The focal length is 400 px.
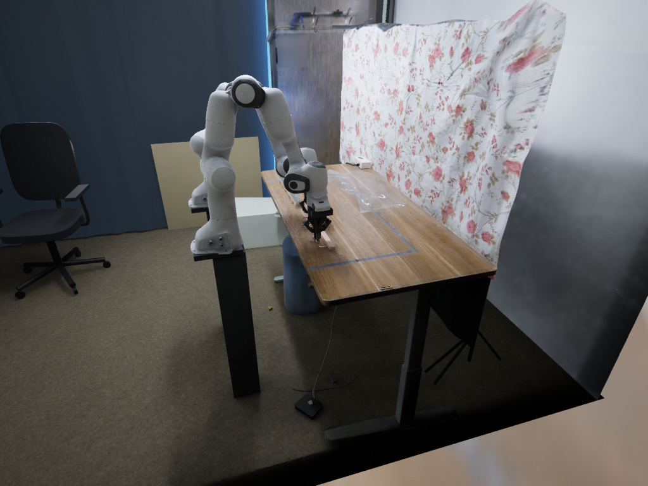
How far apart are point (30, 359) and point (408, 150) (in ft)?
8.23

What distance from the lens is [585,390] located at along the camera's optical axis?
2.16 meters

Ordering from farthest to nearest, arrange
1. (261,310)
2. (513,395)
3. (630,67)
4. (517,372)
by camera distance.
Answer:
(261,310) > (517,372) > (513,395) > (630,67)

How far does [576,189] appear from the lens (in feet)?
6.72

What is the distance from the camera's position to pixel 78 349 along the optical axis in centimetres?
242.6

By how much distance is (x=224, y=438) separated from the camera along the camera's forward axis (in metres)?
1.91

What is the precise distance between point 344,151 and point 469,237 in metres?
1.48

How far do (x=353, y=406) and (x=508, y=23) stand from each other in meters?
1.83

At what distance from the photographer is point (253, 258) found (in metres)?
3.36

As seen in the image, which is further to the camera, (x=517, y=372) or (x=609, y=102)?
(x=517, y=372)

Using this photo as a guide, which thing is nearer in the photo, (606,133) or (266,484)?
(266,484)

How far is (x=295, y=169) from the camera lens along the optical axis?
5.396 feet

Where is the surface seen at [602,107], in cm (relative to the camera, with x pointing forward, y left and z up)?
(185.6, -129.2, 62.6)

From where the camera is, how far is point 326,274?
1569 millimetres

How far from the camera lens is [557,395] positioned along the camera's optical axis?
2.13m

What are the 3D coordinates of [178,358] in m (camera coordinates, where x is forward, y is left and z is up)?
(2.363, 0.857, -0.682)

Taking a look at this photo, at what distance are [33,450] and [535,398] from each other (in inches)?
97.70
